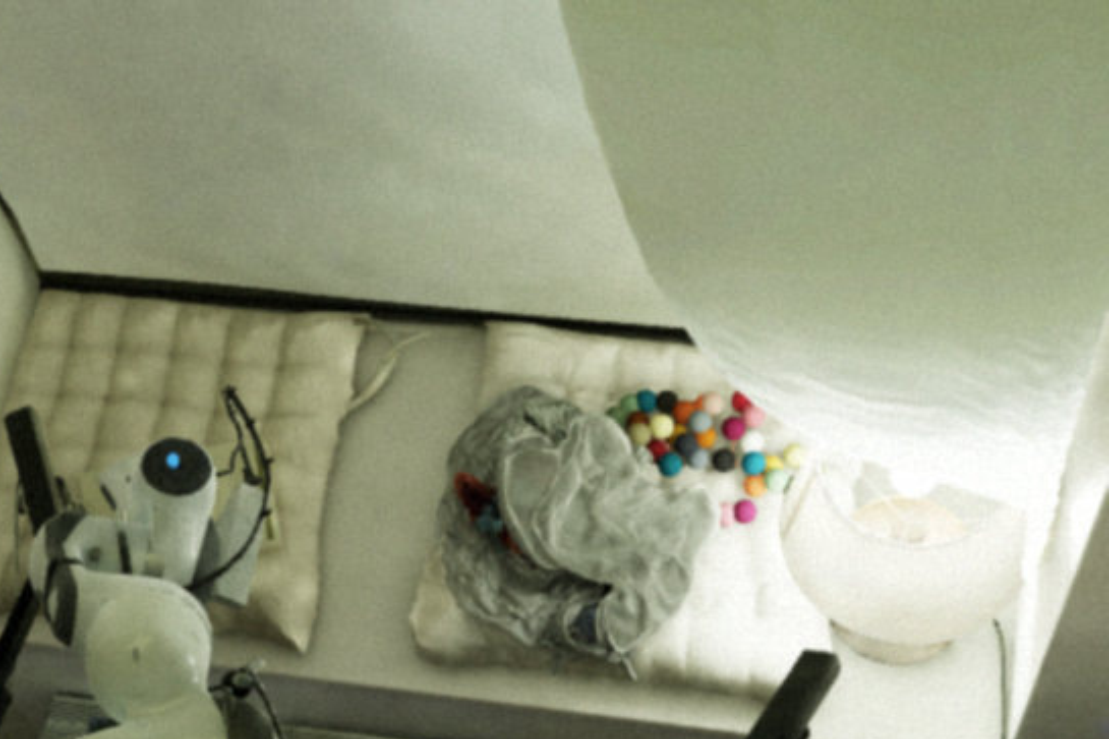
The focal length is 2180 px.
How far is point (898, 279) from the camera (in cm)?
175.1
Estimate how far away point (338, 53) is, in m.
2.179
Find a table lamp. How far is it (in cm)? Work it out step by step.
Pixel: (863, 566)
Edge pixels: (779, 530), (1010, 604)
Apparent size = √((1010 - 779)² + (604 - 530)²) = 243 px
Actual size ≈ 24.3 cm
Depth = focal length × actual size / apparent size = 2180 × 24.3 / 243 = 218.0 cm
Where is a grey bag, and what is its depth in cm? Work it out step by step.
Pixel: (593, 509)
Edge pixels: (499, 624), (630, 442)
Apparent size = √((630 - 499)² + (624 - 442)²) = 224 px
Actual size ≈ 24.9 cm
Depth = focal length × actual size / apparent size = 2180 × 24.9 / 224 = 242.3 cm
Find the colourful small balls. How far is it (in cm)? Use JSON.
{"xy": [696, 457], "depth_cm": 245.9}
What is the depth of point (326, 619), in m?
2.558
